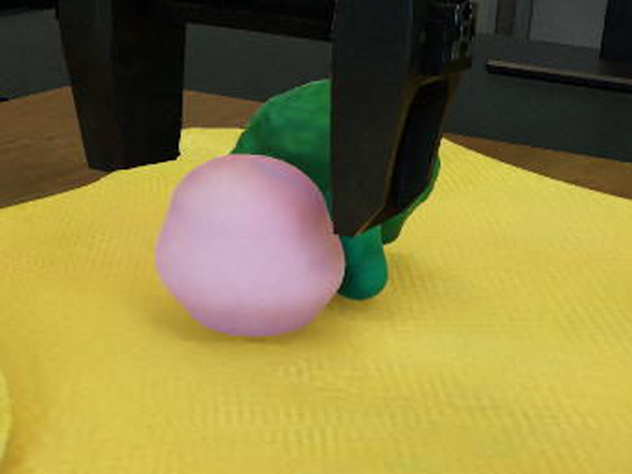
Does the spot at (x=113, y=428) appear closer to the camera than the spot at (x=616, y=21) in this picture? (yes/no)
yes
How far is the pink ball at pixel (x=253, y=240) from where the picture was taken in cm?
Its depth is about 25.6 centimeters.
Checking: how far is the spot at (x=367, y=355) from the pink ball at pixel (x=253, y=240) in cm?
It's about 3.7 centimeters.
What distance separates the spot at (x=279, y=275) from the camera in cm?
Around 25.7 centimeters.
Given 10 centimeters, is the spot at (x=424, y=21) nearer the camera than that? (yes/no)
no
